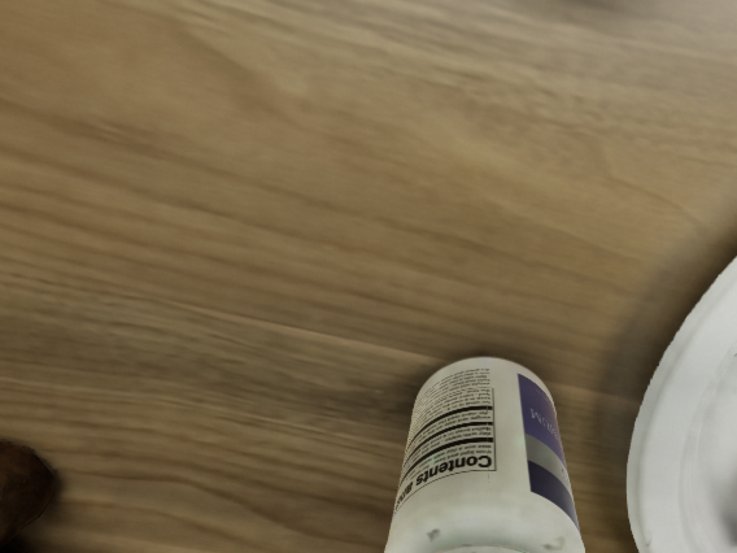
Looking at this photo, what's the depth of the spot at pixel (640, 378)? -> It's roughly 0.148m from the lens.
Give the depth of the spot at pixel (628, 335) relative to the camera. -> It's 0.144m away.
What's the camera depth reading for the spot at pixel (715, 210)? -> 0.125m, roughly.
